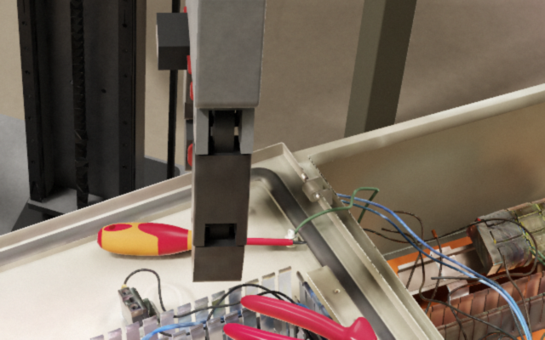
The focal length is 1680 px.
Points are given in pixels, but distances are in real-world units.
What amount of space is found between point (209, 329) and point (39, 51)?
699mm

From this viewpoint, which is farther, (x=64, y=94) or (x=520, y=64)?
(x=520, y=64)

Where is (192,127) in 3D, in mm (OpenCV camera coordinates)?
(-65, -35, 1368)

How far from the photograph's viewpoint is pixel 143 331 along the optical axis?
1.37 metres

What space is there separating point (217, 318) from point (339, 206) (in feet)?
0.70

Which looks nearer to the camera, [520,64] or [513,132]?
[513,132]

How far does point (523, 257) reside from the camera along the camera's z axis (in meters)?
1.61

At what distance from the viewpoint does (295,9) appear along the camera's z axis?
3.05 m

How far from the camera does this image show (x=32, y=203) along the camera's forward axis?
2.13m

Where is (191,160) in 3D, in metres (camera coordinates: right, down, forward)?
(-0.067, -0.008, 1.380)

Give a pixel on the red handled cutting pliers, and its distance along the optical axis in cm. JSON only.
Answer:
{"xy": [298, 316], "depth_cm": 130.8}

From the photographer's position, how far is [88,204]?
2.12 m

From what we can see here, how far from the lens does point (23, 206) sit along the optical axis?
219.6cm

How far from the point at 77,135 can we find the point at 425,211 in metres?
0.52

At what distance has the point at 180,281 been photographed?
4.688 ft

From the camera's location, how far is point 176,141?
282.4 centimetres

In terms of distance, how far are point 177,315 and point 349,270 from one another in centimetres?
16.9

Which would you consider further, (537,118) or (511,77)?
(511,77)
